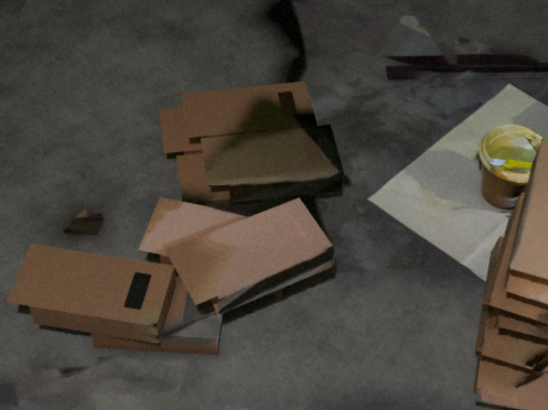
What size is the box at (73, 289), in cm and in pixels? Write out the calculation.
Actual size ≈ 27.8 cm
Opposite edges: (15, 280), (170, 305)
Size in the image = √((170 − 15)² + (305 − 280)²) = 157 px
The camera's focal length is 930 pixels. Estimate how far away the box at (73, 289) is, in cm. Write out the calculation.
Depth = focal length × actual size ÷ size in the image = 930 × 27.8 ÷ 157 = 164.7 cm
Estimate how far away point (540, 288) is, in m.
1.489
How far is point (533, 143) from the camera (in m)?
1.908
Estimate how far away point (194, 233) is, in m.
1.736
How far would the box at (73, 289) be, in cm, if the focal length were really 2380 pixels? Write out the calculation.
Depth = focal length × actual size ÷ size in the image = 2380 × 27.8 ÷ 157 = 421.4 cm
